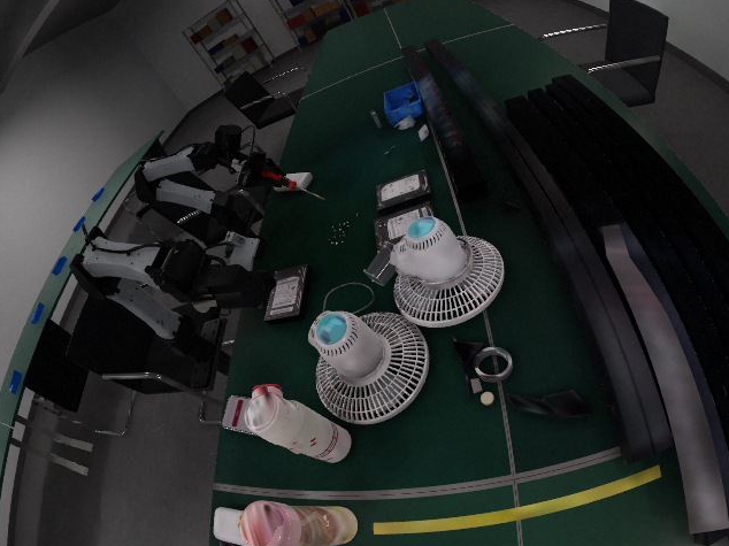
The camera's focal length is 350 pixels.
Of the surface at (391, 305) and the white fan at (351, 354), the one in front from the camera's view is the white fan at (351, 354).
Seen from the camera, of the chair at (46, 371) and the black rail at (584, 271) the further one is the chair.
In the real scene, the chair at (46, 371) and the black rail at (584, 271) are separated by 255.0 cm, point to point.
